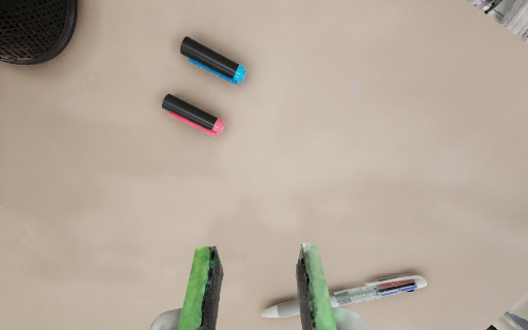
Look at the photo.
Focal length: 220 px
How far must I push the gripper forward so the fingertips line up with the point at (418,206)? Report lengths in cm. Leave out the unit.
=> 5.5
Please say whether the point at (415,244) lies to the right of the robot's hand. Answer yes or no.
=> Yes.
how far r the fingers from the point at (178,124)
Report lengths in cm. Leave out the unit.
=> 9.9
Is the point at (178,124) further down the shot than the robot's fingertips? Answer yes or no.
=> No.
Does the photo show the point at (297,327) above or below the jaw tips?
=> Below.
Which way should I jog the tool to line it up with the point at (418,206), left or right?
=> right
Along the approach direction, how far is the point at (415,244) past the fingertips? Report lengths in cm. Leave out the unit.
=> 4.4
